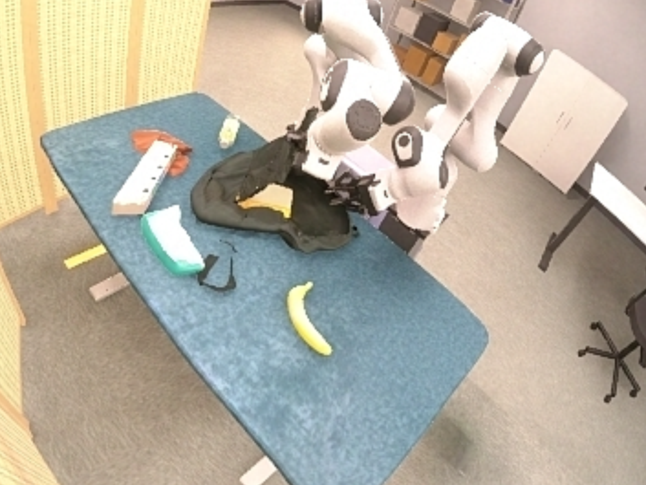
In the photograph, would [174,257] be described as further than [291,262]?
No

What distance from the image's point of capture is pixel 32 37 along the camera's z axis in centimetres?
111.3

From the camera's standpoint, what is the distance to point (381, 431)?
0.84m

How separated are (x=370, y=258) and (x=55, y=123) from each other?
4.710 ft

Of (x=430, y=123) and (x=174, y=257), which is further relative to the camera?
(x=430, y=123)

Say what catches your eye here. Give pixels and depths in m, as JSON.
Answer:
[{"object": "black backpack", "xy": [209, 200], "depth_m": 1.068}, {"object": "orange-red cloth", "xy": [182, 163], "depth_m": 1.196}, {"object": "yellow banana", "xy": [317, 341], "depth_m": 0.913}]

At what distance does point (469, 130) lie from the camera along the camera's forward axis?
3.573ft

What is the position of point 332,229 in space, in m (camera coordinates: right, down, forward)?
(0.027, -0.038, 1.209)

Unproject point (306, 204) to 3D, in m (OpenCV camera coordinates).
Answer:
(-0.051, -0.119, 1.261)

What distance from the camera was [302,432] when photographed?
0.79 metres

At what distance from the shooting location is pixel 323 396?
857mm

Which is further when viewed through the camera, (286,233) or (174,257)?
(286,233)

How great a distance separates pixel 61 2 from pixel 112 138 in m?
0.61

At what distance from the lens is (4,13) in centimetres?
95.8

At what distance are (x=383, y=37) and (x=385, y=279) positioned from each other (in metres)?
0.65

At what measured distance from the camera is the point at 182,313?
878mm

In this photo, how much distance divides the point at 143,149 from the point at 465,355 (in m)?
1.15

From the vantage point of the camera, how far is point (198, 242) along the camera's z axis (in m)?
1.03
